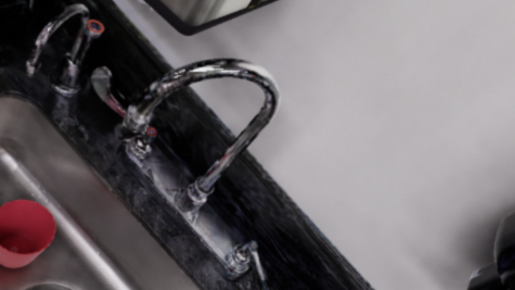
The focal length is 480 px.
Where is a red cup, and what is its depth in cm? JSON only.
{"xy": [16, 225], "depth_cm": 67.7}
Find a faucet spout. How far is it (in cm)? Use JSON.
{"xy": [146, 105], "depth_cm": 42.9}
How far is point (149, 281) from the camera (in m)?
0.71
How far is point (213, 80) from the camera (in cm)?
63.2
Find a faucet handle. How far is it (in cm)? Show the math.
Location: (100, 74)
Endpoints: (97, 68), (114, 110)
Apparent size = √((114 - 97)² + (110 - 68)²) = 45 px
Actual size ≈ 6.0 cm
Distance = focal length · actual size / apparent size = 480 · 6.0 / 45 = 64.0 cm
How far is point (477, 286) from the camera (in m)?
0.46
